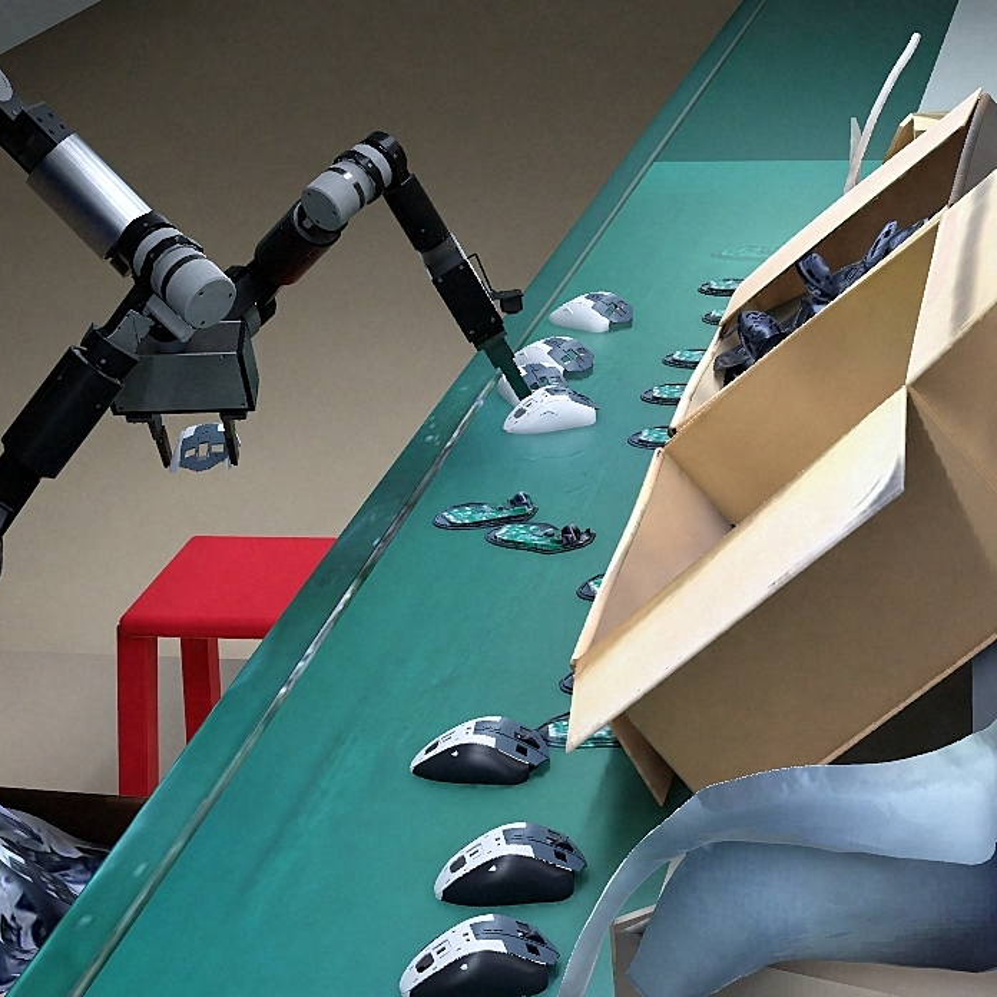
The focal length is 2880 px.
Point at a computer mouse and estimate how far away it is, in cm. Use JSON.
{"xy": [529, 858], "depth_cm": 221.3}
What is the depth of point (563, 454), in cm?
321.4
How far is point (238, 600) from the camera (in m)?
3.74
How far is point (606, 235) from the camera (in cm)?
411.4
